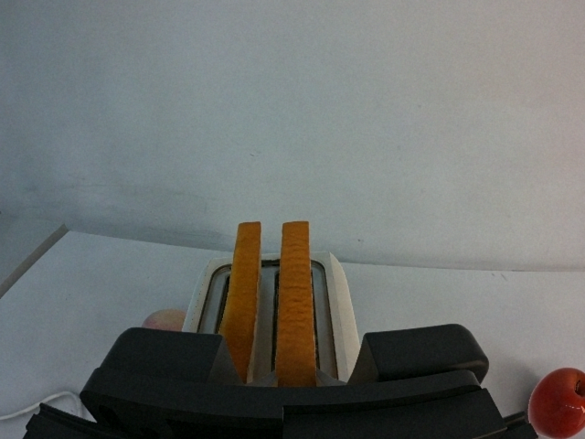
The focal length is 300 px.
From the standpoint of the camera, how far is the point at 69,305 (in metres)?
0.427

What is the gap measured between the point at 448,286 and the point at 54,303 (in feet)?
2.255

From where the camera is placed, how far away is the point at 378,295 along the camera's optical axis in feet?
1.364

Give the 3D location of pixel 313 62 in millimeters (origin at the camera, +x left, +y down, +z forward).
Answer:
(-25, -192, 337)

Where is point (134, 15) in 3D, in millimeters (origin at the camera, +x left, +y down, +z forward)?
(236, -306, 336)

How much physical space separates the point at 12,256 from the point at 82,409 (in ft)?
1.820

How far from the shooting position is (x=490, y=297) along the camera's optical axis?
378mm

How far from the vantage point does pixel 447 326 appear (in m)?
0.045

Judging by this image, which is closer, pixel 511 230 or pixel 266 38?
pixel 266 38

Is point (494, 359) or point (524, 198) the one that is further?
point (524, 198)

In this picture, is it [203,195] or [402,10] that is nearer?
[402,10]

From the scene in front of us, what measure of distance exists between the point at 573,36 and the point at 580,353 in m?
0.426

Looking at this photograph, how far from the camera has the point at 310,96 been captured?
36.2 cm

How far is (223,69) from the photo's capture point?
14.38 inches

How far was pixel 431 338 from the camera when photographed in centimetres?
4.3

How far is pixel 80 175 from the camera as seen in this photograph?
54.4 centimetres

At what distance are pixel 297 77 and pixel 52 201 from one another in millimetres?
718
